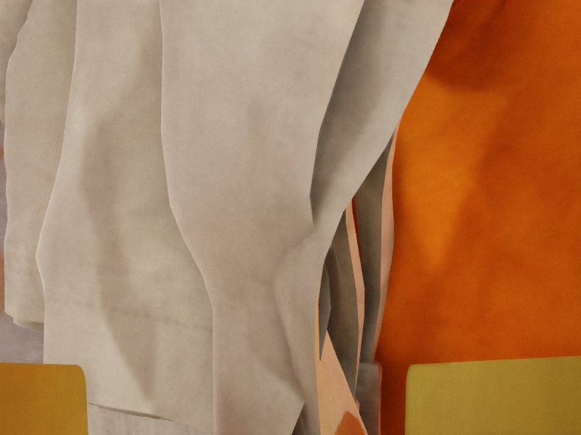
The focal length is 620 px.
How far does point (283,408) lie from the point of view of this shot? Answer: roughly 9.2 cm
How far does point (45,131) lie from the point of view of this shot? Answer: roughly 23.1 cm
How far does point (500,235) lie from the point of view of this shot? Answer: roughly 11.8 cm
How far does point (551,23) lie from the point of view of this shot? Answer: roughly 11.1 cm
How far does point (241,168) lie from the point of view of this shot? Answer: roughly 9.3 cm
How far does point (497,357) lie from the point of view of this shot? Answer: roughly 11.5 cm
